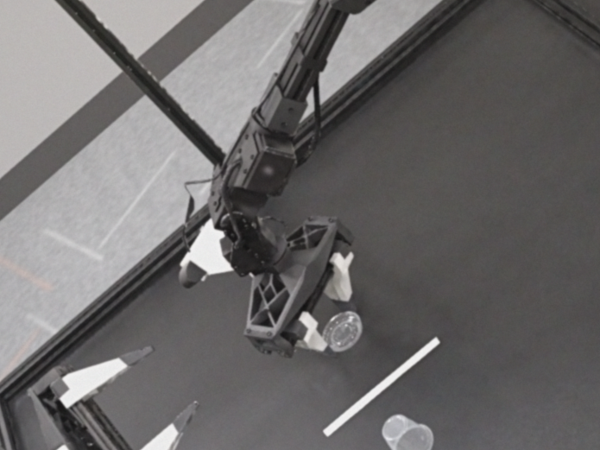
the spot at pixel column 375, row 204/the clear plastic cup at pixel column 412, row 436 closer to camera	the clear plastic cup at pixel column 412, row 436
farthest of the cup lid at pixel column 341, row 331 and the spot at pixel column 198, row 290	the spot at pixel column 198, row 290
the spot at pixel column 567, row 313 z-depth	1.19 m
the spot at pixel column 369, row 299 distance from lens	1.36 m
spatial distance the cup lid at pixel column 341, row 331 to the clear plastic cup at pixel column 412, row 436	0.19 m
